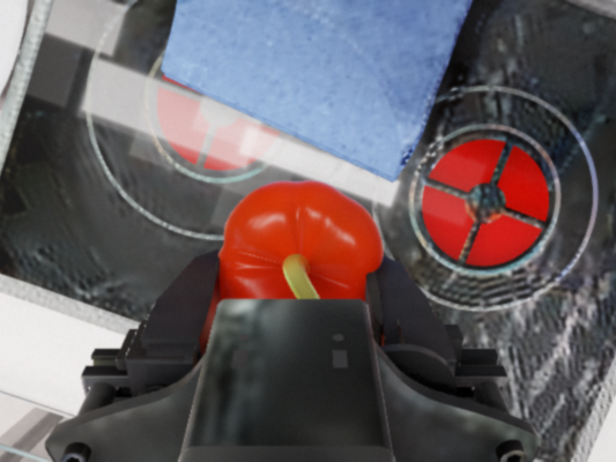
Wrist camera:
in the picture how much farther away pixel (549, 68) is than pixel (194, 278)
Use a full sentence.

With pixel (194, 278) set to zero depth, pixel (549, 68) sits at 7.5 cm.

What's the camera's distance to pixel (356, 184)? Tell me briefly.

Measured from the camera, pixel (356, 184) is 22.9 cm away.

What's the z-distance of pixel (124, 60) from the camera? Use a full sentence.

The distance between the camera and pixel (124, 60) comes out to 22.4 cm.

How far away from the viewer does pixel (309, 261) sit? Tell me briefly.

Looking through the camera, pixel (309, 261) is about 15.8 cm away.

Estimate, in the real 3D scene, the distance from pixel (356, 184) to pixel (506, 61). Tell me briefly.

Between pixel (356, 184) and pixel (506, 61), the distance is 7.6 cm.

